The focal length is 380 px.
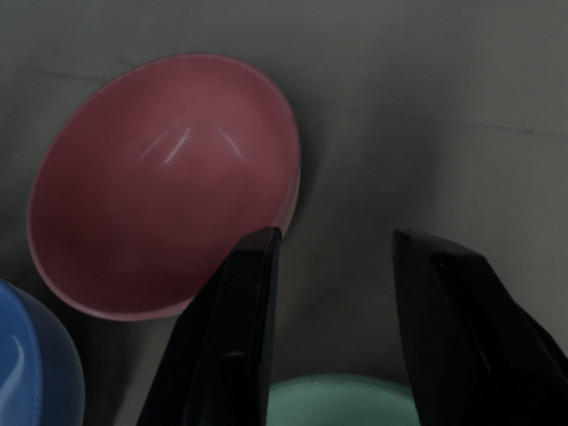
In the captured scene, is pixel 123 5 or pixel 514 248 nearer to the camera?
pixel 514 248

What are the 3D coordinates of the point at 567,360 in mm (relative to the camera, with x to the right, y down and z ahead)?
(43, 23, 58)

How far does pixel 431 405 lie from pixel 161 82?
198 millimetres

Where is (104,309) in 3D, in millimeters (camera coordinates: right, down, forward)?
(-71, 38, 151)

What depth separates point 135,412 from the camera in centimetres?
18.9

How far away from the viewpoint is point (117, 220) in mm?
217

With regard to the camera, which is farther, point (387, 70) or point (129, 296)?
point (387, 70)

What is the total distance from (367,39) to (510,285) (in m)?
0.168

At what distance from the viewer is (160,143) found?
0.751 feet

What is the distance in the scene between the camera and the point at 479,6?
0.232m

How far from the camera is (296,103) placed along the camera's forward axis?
238 millimetres

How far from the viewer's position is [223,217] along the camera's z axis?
0.214 meters

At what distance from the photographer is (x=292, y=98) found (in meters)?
0.240

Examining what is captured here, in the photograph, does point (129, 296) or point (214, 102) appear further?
point (214, 102)

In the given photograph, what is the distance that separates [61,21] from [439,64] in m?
0.316

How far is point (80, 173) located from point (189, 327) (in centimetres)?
17.5

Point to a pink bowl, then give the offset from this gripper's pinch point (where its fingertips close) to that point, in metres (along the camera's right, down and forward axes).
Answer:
(109, 248), offset (-0.107, 0.011, 0.101)

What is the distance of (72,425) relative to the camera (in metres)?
0.159
